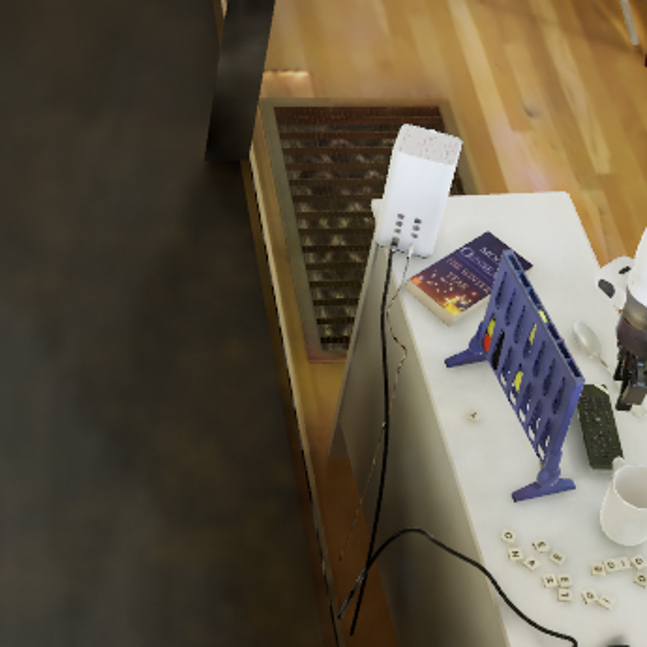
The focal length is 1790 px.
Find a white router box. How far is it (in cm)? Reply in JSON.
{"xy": [411, 205], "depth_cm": 288.6}
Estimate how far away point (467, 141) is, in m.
4.164
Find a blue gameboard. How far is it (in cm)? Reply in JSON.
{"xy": [541, 364], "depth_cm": 256.8}
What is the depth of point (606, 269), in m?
2.490
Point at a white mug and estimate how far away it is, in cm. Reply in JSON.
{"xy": [636, 507], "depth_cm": 261.6}
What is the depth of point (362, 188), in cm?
403.7
